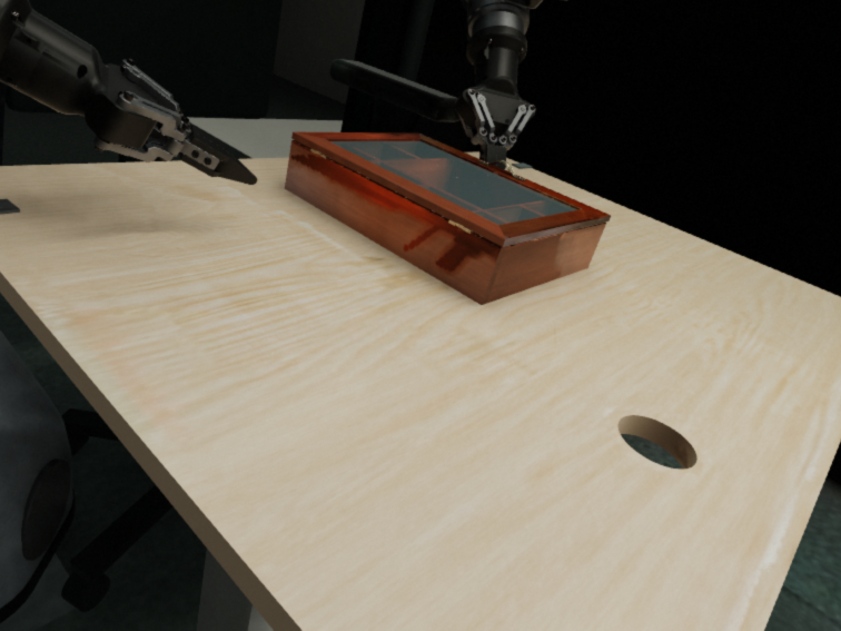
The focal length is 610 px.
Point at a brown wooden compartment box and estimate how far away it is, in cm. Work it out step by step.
Position in the image: (343, 174)
Edges: (298, 132), (571, 273)
Apparent span = √((571 − 298)² + (273 − 132)²) = 307 px
Actual span ≈ 29.7 cm
Depth = focal length × actual span / apparent span = 610 × 29.7 / 307 = 59.0 cm
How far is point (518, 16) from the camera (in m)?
0.713
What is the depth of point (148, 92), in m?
0.437
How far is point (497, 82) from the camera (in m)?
0.698
